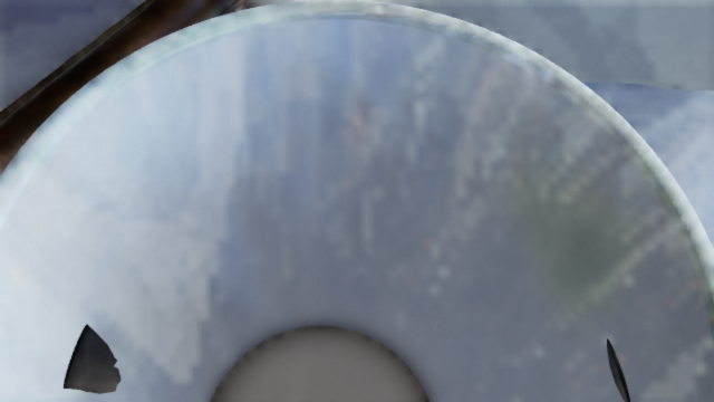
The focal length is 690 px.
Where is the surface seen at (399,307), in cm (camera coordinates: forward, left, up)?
(16.6, -1.0, -2.5)

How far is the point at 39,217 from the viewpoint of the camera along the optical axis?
86 mm

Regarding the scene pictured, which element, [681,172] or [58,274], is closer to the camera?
[58,274]

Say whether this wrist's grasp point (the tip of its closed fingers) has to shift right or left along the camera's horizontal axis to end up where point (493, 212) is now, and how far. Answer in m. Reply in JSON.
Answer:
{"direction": "right", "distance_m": 0.026}

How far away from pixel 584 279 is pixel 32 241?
7.8 centimetres

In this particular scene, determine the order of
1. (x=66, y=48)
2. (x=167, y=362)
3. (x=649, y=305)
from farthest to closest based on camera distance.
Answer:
(x=66, y=48) > (x=167, y=362) > (x=649, y=305)

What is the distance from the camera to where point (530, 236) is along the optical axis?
115mm

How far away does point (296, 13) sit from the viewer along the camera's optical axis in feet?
0.313

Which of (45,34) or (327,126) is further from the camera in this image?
(45,34)

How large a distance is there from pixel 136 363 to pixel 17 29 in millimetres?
178

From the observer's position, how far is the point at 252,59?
0.100m

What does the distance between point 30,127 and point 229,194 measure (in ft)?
0.406

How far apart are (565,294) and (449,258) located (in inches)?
1.24

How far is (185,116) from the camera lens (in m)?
0.102

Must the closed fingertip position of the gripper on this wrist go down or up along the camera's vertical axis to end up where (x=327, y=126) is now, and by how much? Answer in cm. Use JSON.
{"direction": "up", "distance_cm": 2.6}

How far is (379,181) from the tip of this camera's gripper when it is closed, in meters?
0.019

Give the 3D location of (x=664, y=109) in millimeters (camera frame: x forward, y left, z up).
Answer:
(138, -61, 18)

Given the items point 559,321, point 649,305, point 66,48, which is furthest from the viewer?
point 66,48

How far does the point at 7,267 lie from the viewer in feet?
0.266

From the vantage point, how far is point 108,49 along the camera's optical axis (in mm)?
229

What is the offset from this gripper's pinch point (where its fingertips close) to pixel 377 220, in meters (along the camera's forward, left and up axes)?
(0.016, -0.006, 0.010)

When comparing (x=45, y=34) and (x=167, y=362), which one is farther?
(x=45, y=34)

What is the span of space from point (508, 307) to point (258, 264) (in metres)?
0.054

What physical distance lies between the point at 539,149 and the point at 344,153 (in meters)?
0.036

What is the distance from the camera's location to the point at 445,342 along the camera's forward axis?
15.9 cm

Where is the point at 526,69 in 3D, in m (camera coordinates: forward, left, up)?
(0.095, -0.023, 0.018)

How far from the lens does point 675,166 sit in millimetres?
150
